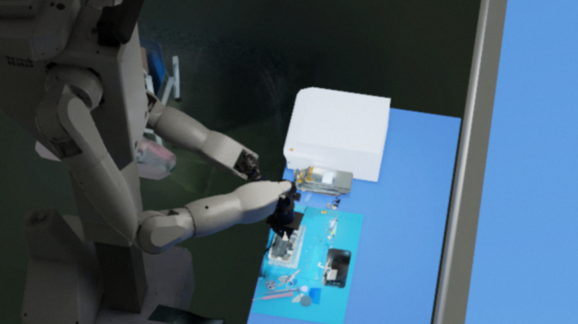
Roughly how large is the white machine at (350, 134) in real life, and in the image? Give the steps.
Physical span ≈ 31.6 cm
Edge pixels: (289, 126), (385, 140)
Span in pixels = sqrt((385 - 289)^2 + (140 - 126)^2) = 97 px
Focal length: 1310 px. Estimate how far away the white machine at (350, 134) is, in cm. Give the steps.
Depth = focal length * physical span / span in pixels = 1310 * 31.6 / 97 = 426.8 cm
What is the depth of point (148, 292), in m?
4.656
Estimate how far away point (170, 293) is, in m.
4.656
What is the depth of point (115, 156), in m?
3.828
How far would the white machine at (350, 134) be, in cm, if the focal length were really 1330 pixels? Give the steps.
Depth = focal length * physical span / span in pixels = 1330 * 31.6 / 97 = 433.3 cm
